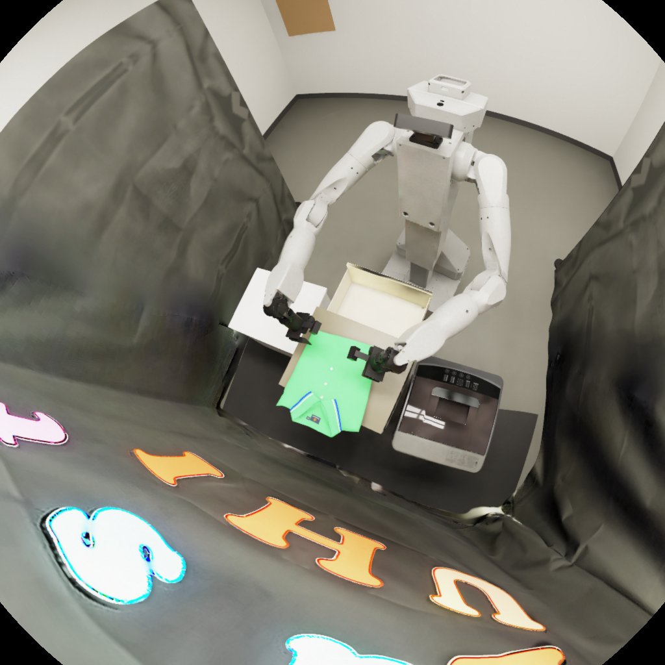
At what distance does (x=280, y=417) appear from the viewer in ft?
6.73

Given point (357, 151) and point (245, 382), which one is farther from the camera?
point (245, 382)

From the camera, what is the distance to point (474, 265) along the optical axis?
2072 mm

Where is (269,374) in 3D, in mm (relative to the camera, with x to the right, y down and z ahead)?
(-470, 314, 2163)

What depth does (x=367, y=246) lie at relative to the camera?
2302 millimetres

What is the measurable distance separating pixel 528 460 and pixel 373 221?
7.292 ft

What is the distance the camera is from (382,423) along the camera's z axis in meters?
1.03

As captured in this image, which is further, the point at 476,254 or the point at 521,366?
the point at 476,254

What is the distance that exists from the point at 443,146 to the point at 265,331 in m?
1.31

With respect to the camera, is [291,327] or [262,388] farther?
[262,388]

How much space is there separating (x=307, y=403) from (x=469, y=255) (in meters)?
1.42

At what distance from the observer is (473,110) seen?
68.5cm

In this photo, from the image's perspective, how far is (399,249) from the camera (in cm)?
188.5

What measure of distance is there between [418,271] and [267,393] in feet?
4.48

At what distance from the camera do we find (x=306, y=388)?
3.590 feet

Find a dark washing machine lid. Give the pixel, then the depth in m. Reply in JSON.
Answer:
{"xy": [439, 410], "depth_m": 1.220}

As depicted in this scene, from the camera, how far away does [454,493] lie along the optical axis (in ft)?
5.43

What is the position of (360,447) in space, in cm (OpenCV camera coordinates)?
(18.6, 77.8, 188.3)
